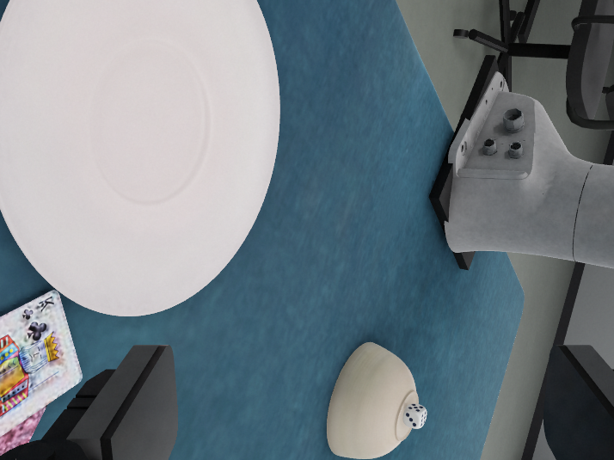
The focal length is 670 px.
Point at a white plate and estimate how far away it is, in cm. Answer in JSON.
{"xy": [146, 217], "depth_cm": 36.5}
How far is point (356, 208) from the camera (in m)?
0.591
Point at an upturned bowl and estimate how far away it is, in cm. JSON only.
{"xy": [366, 414], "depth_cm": 61.0}
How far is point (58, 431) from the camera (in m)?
0.109
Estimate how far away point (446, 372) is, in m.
0.910
